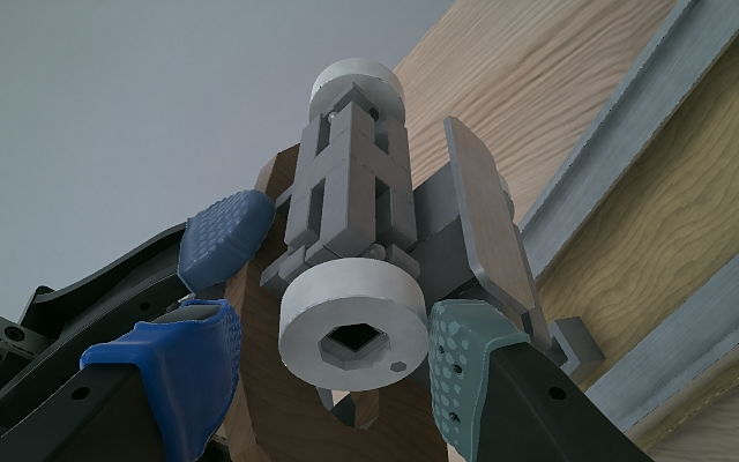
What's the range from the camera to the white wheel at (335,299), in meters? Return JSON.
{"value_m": 0.120}
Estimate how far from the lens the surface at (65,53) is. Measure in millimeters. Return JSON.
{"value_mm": 1008}
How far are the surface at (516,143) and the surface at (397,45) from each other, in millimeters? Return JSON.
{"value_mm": 882}
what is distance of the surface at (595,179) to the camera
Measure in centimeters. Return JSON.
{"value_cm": 29.7}
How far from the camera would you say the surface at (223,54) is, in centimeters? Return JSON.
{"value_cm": 110.7}
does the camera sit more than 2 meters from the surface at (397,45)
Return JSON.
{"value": false}
